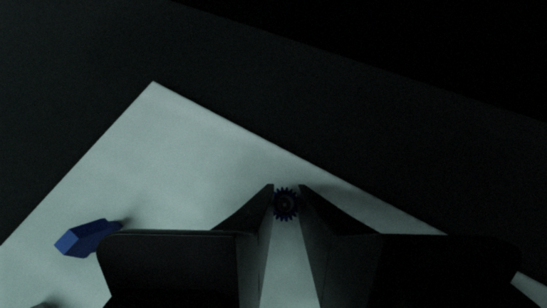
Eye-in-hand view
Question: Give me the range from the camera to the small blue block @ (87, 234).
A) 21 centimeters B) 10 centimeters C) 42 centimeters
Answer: B) 10 centimeters

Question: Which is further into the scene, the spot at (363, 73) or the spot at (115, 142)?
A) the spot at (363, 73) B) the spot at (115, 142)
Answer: A) the spot at (363, 73)

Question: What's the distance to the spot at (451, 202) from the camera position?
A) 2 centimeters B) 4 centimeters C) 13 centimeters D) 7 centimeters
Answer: C) 13 centimeters

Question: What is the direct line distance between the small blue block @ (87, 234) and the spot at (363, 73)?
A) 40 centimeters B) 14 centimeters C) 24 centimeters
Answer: C) 24 centimeters

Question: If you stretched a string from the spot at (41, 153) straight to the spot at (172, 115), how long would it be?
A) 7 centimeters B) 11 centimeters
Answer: B) 11 centimeters

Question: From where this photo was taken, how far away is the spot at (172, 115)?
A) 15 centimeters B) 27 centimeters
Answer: A) 15 centimeters

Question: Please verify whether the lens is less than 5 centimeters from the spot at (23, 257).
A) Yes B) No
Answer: B) No

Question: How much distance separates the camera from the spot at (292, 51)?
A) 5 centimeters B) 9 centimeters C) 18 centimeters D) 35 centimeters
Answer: C) 18 centimeters

